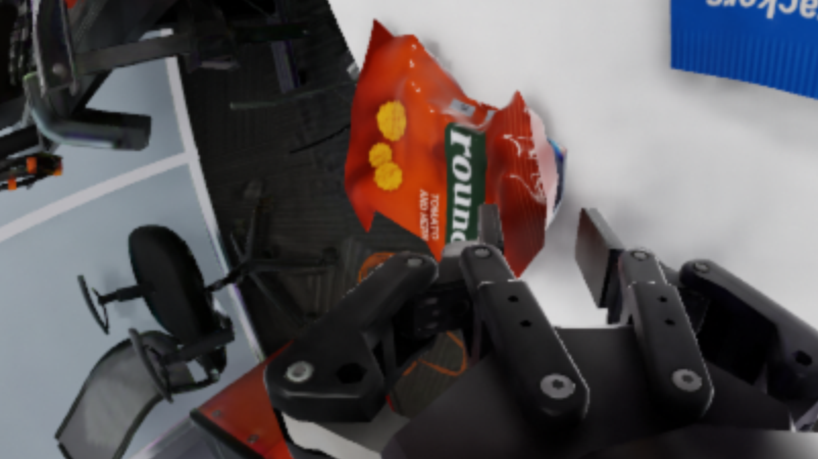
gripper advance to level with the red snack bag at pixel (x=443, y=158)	2.4 inches
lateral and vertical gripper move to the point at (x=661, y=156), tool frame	right 2.6 inches; up 0.7 inches
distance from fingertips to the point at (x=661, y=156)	3.1 inches
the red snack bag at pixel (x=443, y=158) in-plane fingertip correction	left 1.5 inches; up 0.4 inches
